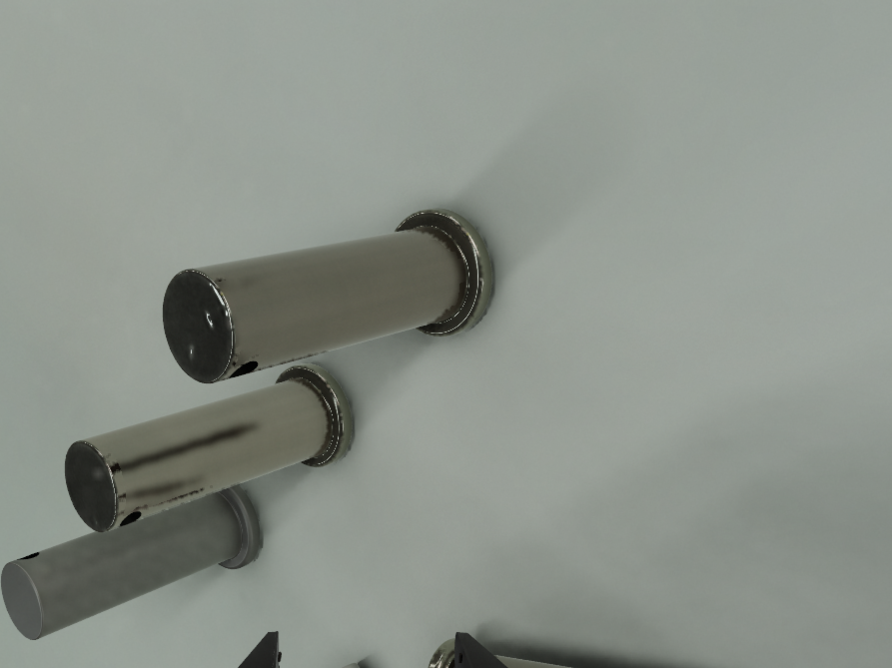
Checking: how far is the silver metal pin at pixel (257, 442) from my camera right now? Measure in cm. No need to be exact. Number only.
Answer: 23
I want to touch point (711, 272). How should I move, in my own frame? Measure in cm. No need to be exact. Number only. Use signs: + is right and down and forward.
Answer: [6, -6, 2]
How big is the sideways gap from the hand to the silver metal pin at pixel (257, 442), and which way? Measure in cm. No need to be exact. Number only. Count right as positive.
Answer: -2
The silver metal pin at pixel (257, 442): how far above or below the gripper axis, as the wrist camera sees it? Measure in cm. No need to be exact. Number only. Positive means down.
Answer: -2
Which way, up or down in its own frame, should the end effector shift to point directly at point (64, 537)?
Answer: down
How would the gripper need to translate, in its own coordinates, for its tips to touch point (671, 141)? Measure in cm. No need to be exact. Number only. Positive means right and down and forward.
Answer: [5, -8, 2]
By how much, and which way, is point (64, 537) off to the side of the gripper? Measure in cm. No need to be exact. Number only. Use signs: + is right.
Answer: -10
